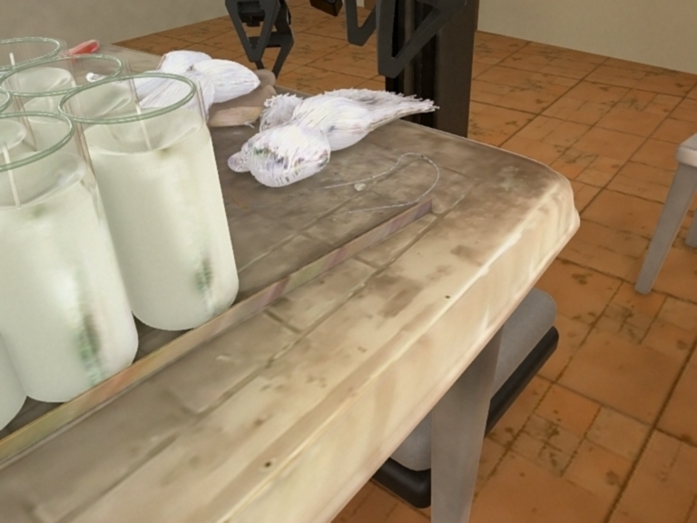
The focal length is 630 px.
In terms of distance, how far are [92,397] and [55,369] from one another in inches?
1.05

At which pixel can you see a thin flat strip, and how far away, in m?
(173, 347), 0.393 m

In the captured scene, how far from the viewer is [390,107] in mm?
664

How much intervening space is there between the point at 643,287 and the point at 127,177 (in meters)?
1.410

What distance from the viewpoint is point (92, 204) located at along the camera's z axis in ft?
1.109

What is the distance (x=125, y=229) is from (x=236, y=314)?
92mm

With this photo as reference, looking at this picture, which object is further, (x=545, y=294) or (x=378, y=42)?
(x=545, y=294)

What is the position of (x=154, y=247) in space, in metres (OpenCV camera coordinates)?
(-0.117, -0.008, 0.378)

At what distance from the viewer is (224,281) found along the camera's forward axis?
0.417 metres

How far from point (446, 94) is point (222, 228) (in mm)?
659

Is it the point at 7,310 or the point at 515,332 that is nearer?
the point at 7,310

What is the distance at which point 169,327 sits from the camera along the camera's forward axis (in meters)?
0.411

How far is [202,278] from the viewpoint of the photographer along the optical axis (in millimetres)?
401

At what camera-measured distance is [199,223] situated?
38.4 centimetres

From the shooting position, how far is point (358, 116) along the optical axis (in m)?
0.614

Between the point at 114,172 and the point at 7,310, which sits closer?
the point at 7,310

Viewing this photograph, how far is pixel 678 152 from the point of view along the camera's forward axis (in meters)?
1.303

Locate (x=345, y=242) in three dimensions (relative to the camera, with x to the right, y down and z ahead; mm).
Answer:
(-3, -15, 496)
